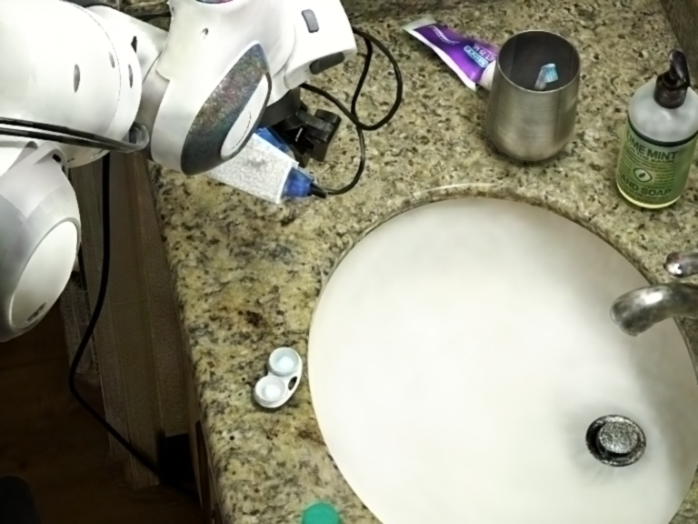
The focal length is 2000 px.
distant one of the black power cable at <157, 471>, the faucet at <634, 320> = black power cable
point <38, 201> vs the green soap bottle at <646, 173> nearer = point <38, 201>
spatial distance the green soap bottle at <646, 173> to the faucet at <634, 320> (centimeters) = 17
the grey metal cup at <534, 132> distance to camera (centimeters) = 189
point <693, 172> depth from viewpoint (centimeters) = 193
point <630, 15> depth (centimeters) = 205
lens-to-point <545, 364> distance (centimeters) = 198
far object point <224, 122> vs point <271, 428> = point <271, 428>
